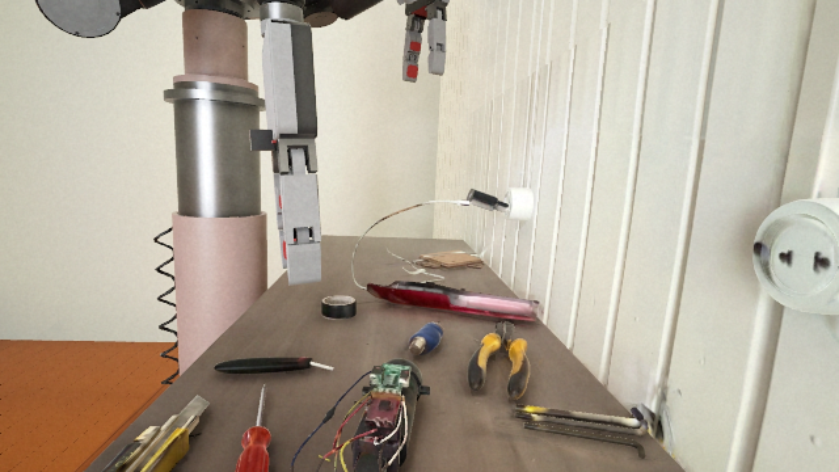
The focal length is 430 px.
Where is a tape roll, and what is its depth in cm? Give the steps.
Location: (333, 306)
Edges: (321, 307), (356, 307)
Size in pixels = 356 − 321 = 35 px
Physical size ≈ 4.6 cm
Depth = focal length × physical size / size in pixels = 430 × 4.6 / 35 = 56.5 cm
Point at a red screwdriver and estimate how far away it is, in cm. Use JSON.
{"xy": [260, 438], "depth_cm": 29.6}
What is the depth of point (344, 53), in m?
2.019
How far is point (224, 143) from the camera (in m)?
0.710
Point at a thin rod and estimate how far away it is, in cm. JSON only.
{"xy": [643, 429], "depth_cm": 34.3}
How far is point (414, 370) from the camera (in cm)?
36.4
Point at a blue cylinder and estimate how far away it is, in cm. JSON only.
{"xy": [433, 331], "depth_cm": 48.8}
